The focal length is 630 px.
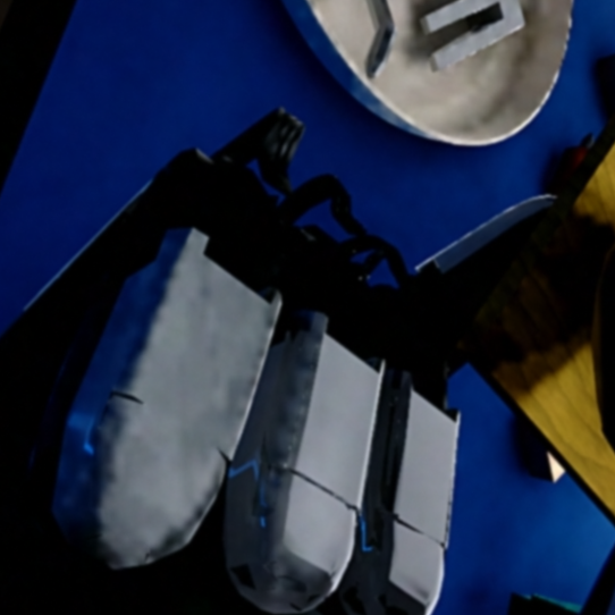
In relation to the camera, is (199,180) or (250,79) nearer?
(199,180)

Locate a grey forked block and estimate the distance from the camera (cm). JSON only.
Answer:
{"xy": [491, 16], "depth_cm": 28.3}

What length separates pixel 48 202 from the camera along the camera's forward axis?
6.75 inches

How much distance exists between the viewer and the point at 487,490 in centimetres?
31.4

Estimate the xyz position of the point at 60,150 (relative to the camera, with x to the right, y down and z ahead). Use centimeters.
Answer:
(-7.0, -4.5, 17.3)

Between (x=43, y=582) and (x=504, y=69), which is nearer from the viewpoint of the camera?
(x=43, y=582)

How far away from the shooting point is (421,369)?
0.10 m

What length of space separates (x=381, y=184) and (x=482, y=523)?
16.9 cm

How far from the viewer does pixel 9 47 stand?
16.4cm

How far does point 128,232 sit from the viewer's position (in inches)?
3.05

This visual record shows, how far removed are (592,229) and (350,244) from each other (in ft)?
0.14

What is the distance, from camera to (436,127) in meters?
0.27

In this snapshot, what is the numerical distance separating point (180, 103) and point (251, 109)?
2.9 centimetres

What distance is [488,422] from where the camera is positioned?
31.4 centimetres

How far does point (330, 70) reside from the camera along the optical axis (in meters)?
0.22

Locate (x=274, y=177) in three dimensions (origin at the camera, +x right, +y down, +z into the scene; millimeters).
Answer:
(-4, -15, 74)

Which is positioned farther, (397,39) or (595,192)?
(397,39)

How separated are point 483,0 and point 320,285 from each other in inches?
9.19
